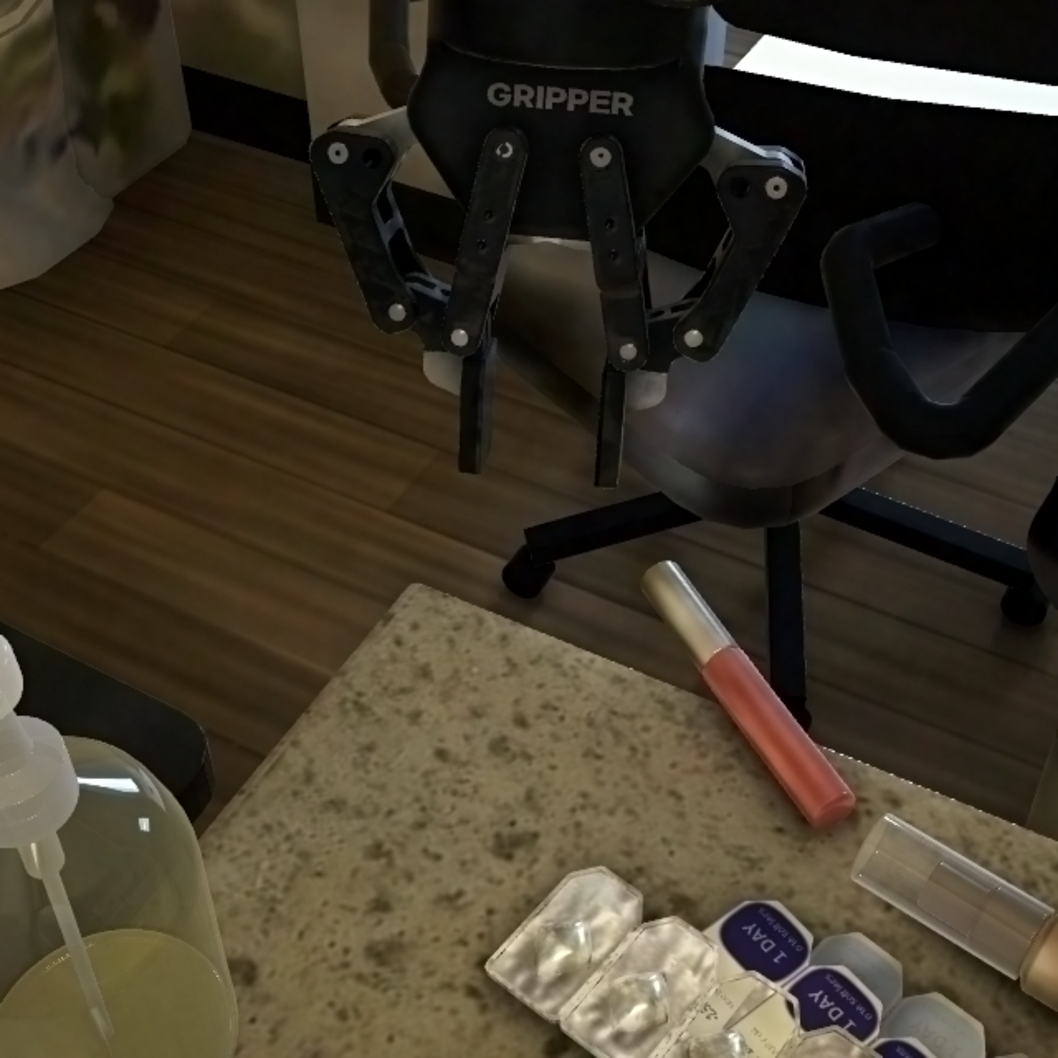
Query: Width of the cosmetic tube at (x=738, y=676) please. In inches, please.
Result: 0.7
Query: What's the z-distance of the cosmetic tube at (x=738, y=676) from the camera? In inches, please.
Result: 21.8
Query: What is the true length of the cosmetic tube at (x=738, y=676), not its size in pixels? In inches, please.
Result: 2.9
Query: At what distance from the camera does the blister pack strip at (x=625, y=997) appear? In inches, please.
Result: 18.5
